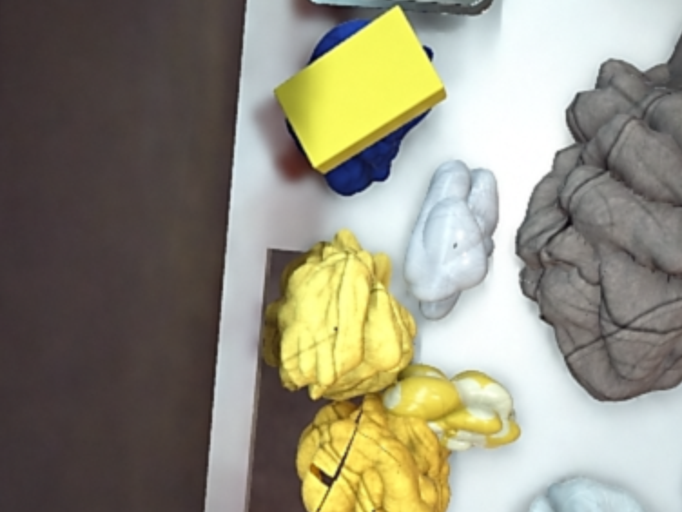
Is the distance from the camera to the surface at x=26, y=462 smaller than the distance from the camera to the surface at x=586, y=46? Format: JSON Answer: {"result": true}
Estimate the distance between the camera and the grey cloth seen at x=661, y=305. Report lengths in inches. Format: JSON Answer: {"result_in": 17.8}
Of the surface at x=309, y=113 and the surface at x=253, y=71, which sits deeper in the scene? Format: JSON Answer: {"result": "surface at x=253, y=71"}
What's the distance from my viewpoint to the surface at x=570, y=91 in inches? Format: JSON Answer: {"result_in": 20.2}
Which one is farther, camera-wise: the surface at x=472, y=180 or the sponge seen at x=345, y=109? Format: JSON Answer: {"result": "surface at x=472, y=180"}
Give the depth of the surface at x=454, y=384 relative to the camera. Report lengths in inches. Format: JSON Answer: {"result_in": 19.5}
